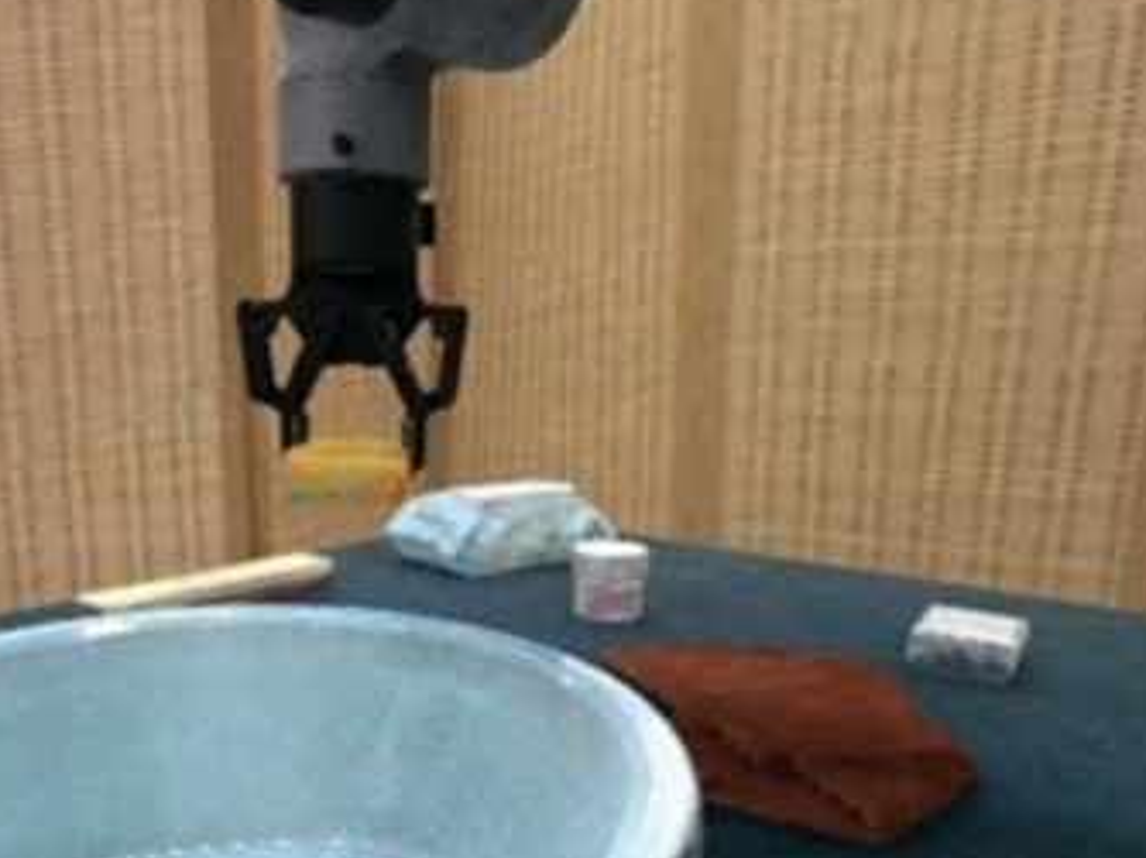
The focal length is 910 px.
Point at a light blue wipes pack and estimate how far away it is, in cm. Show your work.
Pixel: (516, 526)
Opposite edges: (395, 543), (593, 511)
Apparent size = √((593 - 395)² + (543 - 511)²) = 201 px
True size ≈ 18.7 cm
Distance from the camera = focal length · true size / apparent size = 910 · 18.7 / 201 = 84.7 cm
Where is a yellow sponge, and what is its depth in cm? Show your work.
Pixel: (320, 475)
Opposite edges: (284, 471), (407, 471)
Apparent size = 407 - 284 = 123 px
True size ≈ 6.9 cm
Distance from the camera = focal length · true size / apparent size = 910 · 6.9 / 123 = 51.0 cm
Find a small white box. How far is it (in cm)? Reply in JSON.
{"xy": [983, 643], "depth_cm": 52.6}
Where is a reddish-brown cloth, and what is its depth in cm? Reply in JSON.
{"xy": [780, 760], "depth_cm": 39.6}
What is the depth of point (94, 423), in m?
1.066
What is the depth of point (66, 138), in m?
0.999
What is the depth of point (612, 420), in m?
1.318
